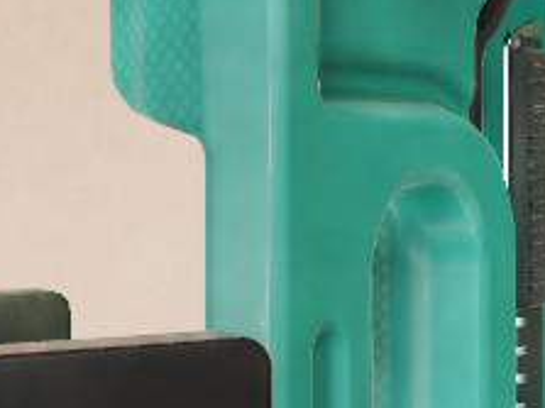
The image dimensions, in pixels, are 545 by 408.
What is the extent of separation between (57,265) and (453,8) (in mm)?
420

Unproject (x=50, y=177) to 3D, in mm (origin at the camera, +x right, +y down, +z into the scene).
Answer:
(-102, -12, 575)

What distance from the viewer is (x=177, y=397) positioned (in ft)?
0.319

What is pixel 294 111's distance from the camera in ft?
0.454

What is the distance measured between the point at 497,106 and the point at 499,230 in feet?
0.080

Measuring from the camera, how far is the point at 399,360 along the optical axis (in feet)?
0.605

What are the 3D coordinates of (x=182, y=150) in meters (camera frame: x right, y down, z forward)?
(-0.038, -0.023, 0.530)

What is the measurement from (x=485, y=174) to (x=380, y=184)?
0.028m

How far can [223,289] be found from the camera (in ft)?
0.466

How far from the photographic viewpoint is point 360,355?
0.149 m

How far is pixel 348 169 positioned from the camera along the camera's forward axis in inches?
5.79

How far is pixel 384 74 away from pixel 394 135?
12mm

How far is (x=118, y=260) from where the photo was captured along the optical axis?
0.553m

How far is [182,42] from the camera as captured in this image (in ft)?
0.480

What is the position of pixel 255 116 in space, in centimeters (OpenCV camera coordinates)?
(-0.2, -1.0, 13.9)

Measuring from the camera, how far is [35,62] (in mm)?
578
